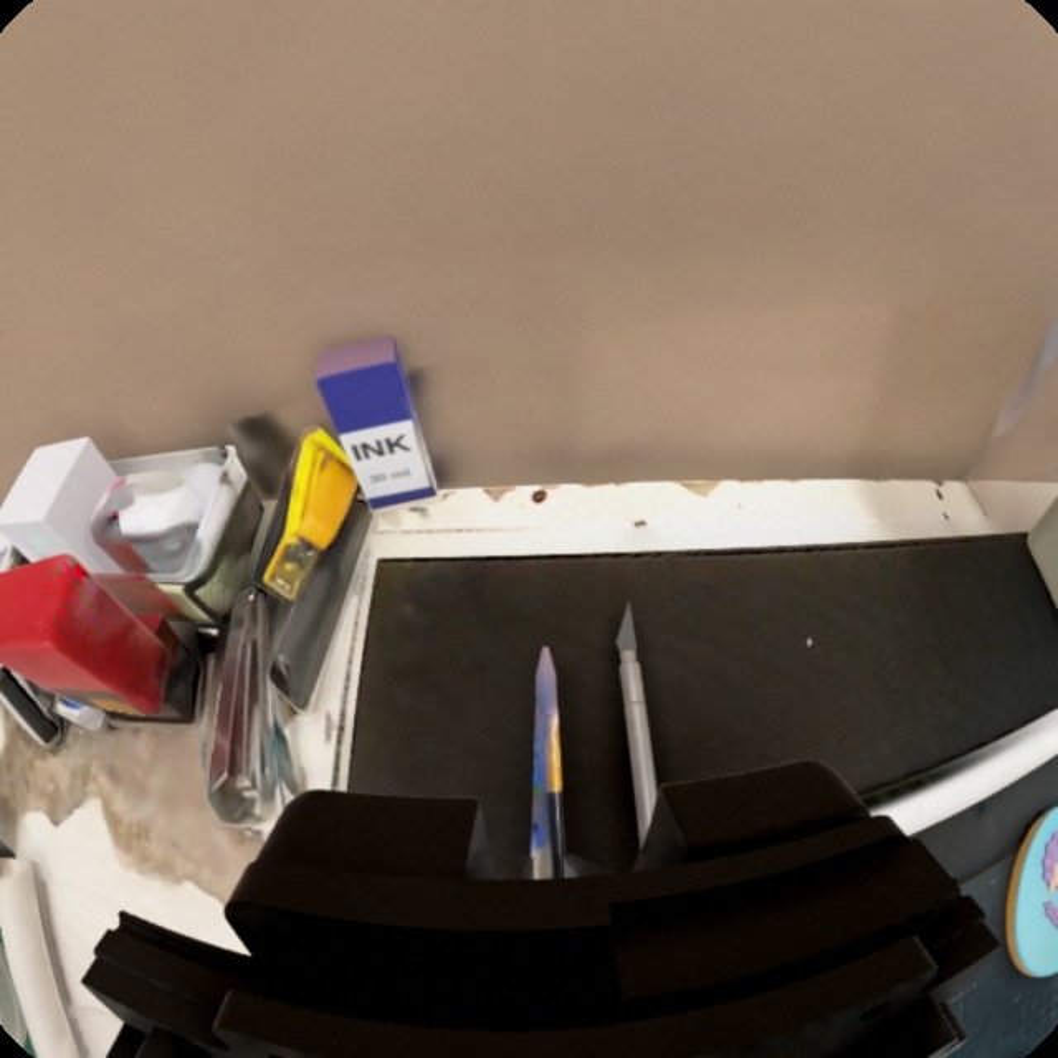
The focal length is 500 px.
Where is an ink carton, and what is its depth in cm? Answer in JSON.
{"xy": [362, 417], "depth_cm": 22.2}
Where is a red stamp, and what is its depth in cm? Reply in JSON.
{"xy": [121, 673], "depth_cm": 14.8}
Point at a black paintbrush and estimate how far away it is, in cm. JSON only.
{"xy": [544, 867], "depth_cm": 12.4}
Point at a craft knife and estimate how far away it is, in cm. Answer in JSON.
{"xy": [637, 721], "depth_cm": 18.0}
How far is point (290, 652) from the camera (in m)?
0.213
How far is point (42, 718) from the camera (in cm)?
17.2
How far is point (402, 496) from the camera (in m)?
0.278
